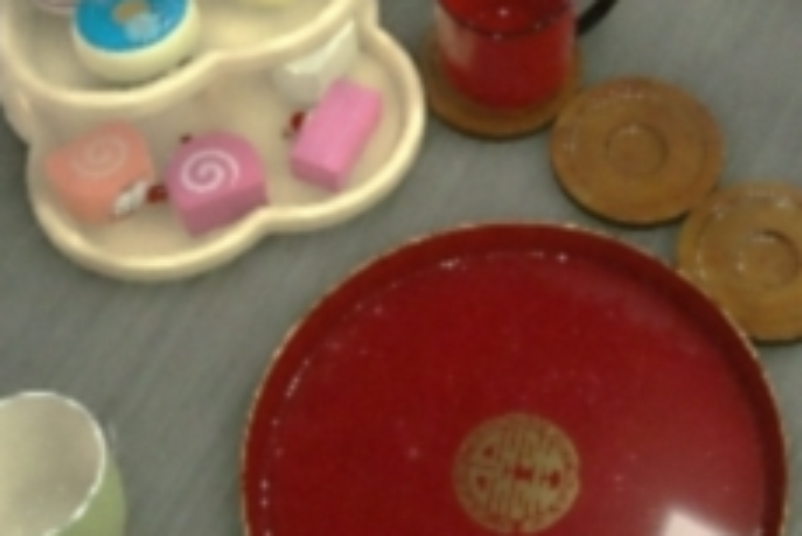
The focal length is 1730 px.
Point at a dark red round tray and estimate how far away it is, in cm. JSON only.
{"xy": [485, 401], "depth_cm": 99.9}
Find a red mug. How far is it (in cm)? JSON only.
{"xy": [523, 61], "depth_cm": 106.7}
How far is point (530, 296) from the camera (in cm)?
104.1
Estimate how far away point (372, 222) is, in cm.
107.5
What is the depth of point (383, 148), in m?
1.104
